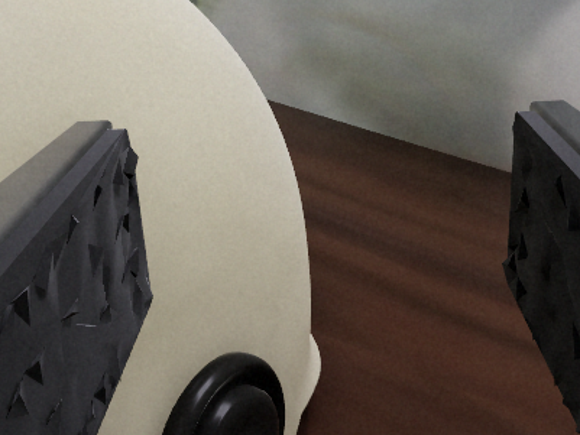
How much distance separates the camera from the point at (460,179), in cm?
45.8cm.
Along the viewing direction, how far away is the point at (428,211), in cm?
40.9cm.
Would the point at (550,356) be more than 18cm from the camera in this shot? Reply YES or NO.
NO.
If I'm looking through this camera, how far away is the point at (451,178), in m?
0.458m.
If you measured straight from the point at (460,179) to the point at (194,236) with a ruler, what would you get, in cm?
31.9cm.
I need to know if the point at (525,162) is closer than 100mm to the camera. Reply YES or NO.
YES.
